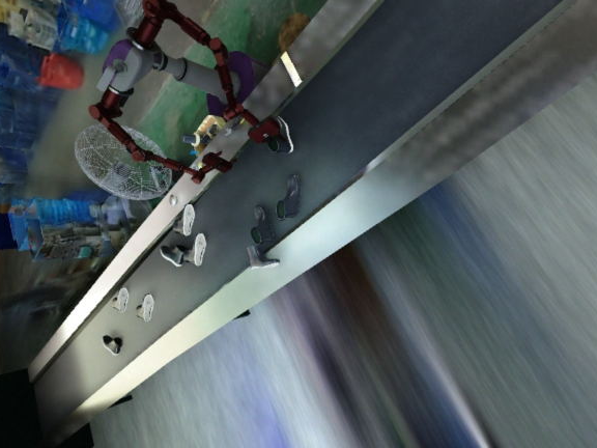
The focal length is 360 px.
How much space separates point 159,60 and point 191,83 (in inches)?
9.89

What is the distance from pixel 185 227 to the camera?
2.686 m

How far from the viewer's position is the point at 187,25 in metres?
1.944

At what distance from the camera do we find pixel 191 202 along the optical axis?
2.693m

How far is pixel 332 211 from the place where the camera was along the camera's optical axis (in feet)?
6.148

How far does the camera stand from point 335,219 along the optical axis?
1.861 m

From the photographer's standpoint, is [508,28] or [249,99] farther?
[249,99]

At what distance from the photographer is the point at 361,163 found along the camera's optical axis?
1.817 meters

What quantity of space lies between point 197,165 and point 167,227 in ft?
2.044

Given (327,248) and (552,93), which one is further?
(327,248)

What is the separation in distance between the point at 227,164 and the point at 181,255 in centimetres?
86.6

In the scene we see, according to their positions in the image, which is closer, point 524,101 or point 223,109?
point 524,101

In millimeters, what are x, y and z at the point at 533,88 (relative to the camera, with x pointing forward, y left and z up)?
(1315, -866, 500)

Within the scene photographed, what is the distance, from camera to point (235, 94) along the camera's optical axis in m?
2.734

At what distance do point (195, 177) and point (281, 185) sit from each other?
582 mm

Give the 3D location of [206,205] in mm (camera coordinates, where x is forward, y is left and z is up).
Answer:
(2604, 651, 130)

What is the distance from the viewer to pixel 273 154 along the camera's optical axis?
2.202 meters
